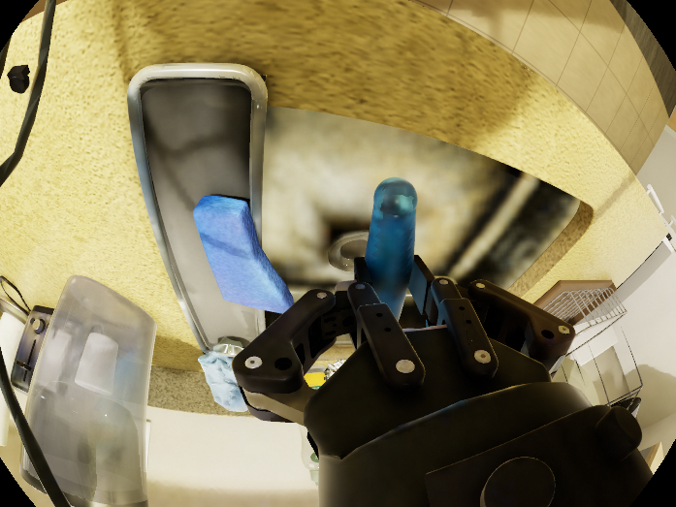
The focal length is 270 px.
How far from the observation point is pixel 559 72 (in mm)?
764

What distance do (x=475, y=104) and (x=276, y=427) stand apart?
623 millimetres

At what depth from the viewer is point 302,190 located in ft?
1.23

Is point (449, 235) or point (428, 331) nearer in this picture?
point (428, 331)

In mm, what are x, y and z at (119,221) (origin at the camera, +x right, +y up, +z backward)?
(-192, 29, -180)

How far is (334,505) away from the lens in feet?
0.11

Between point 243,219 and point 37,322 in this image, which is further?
point 37,322

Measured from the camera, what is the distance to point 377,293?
16.0cm

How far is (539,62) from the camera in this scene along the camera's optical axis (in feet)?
2.45

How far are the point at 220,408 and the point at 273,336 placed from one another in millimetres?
520

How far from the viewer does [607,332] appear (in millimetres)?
837

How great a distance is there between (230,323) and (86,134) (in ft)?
0.92

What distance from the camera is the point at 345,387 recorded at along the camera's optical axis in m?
0.07

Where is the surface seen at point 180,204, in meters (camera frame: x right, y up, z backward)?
(-0.120, 0.038, -0.179)

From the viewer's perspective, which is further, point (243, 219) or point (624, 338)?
point (624, 338)

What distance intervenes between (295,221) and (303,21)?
32.8 centimetres

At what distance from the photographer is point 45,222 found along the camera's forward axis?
6.09 inches
